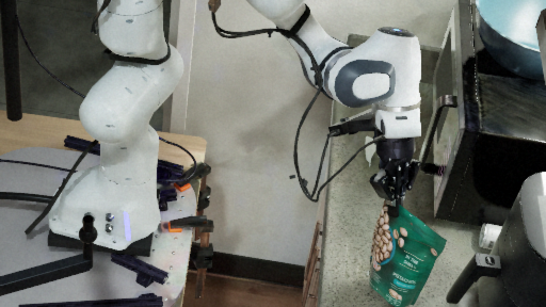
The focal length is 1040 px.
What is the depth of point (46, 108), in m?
3.63
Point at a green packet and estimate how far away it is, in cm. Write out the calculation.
Pixel: (395, 267)
Opposite edges: (372, 242), (429, 272)
Size in the image = √((429 - 372)² + (272 - 242)²) = 64 px
Real size ≈ 13.0 cm
Depth = focal length × real size / size in the image = 1040 × 13.0 / 64 = 211.2 cm
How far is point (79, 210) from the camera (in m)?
2.03
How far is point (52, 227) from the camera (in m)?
2.06
